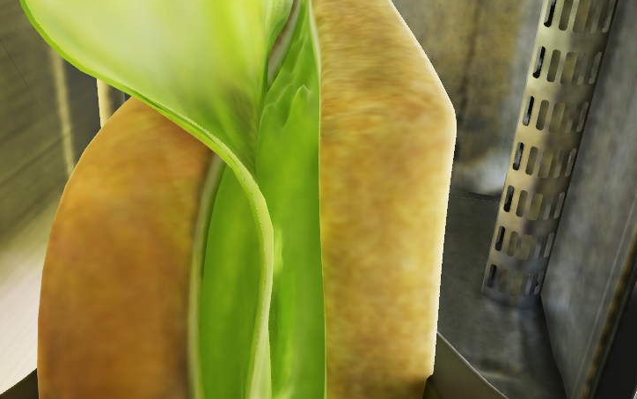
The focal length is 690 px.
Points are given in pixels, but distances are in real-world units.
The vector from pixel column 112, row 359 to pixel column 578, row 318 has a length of 26.5 centimeters.
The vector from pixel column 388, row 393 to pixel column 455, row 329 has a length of 25.4 centimeters.
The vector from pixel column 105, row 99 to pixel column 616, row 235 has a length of 21.9 centimeters.
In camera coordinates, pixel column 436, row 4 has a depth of 42.8 centimeters.
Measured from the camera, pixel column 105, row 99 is 9.7 centimeters away.
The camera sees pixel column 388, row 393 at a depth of 8.5 centimeters.
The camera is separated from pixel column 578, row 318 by 29.5 centimeters.
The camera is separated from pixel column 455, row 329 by 33.0 centimeters.
